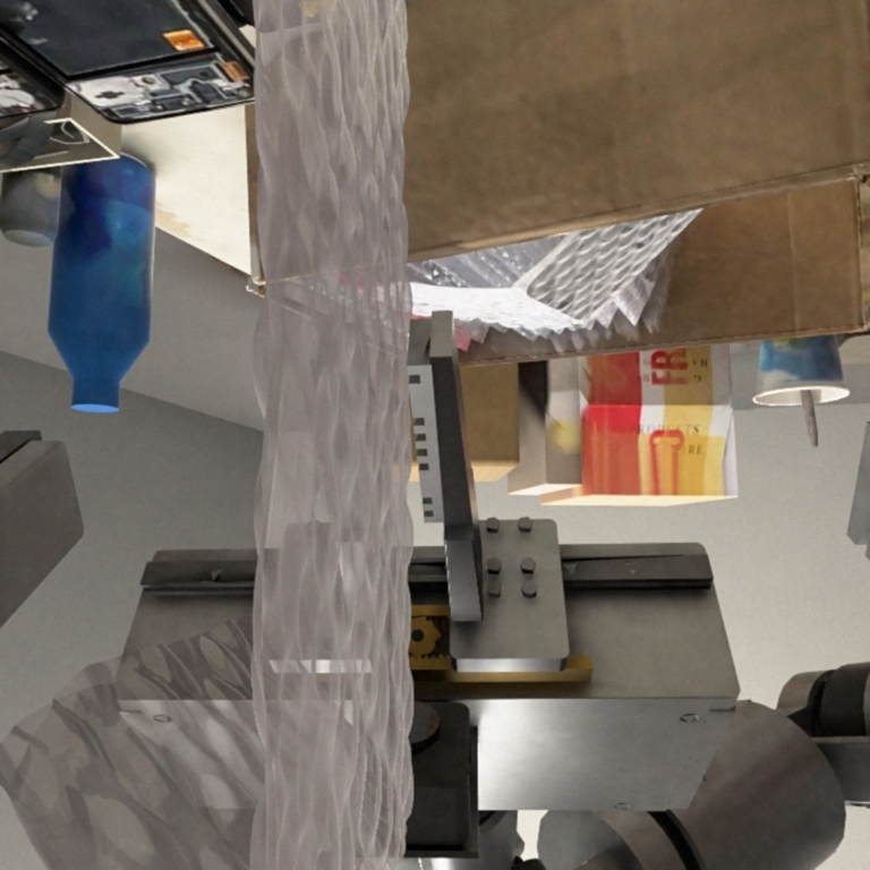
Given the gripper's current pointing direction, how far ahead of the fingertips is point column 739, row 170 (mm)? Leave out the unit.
217
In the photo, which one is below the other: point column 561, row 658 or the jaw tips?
point column 561, row 658
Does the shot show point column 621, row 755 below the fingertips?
yes
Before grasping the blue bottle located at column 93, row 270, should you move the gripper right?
no
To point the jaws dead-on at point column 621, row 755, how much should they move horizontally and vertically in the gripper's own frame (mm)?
right: 42; down: 118
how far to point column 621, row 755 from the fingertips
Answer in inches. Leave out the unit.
6.0
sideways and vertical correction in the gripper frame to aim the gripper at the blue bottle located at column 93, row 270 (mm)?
left: 195; down: 45
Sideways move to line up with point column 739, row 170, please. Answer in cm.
right: 9.2
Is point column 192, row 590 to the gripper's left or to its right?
left
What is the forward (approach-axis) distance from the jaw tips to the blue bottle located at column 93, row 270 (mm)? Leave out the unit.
345
